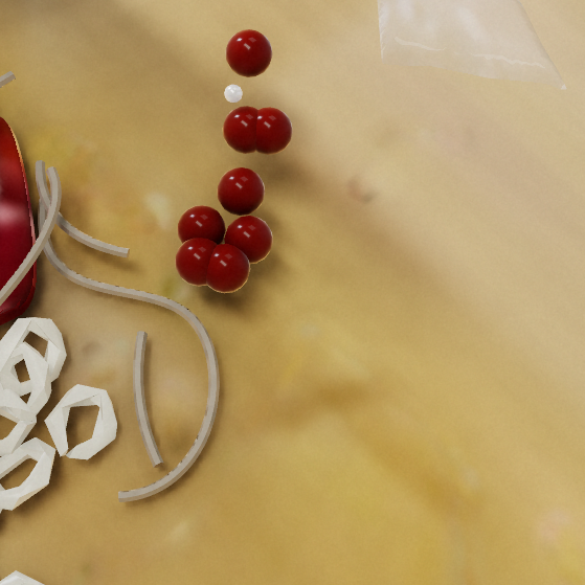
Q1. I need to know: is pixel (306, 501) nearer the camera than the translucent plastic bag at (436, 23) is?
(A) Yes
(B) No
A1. A

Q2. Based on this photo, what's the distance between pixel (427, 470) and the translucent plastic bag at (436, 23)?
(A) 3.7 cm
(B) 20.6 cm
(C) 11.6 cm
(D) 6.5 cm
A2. C

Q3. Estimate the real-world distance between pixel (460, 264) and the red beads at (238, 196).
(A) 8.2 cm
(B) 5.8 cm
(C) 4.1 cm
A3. B

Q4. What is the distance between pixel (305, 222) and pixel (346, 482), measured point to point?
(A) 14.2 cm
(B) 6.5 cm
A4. B

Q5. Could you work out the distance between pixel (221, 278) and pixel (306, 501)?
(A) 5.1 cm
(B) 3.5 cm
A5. A

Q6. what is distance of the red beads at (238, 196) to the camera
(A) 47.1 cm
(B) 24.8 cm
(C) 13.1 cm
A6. B

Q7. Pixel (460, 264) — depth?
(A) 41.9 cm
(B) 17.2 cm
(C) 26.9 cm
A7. C

